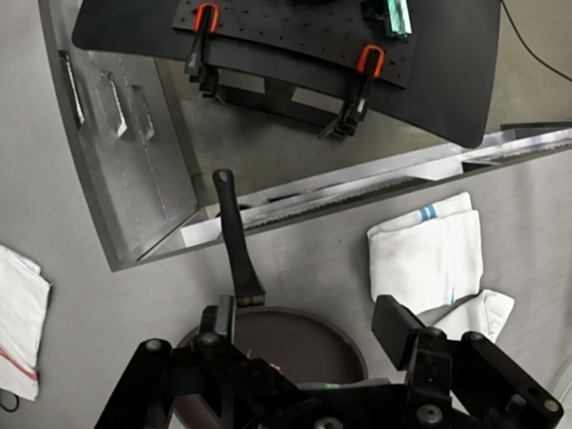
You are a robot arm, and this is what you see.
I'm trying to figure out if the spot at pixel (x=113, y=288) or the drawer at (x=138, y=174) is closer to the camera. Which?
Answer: I'd say the spot at pixel (x=113, y=288).
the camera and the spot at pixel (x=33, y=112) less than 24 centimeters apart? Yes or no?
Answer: no
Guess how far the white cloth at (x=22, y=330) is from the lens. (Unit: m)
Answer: 0.459 meters.
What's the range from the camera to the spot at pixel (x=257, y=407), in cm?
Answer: It's roughly 7.3 centimeters from the lens.
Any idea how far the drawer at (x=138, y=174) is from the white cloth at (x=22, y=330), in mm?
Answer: My estimate is 453 millimeters.
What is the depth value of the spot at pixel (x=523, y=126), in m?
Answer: That's 1.206 meters.
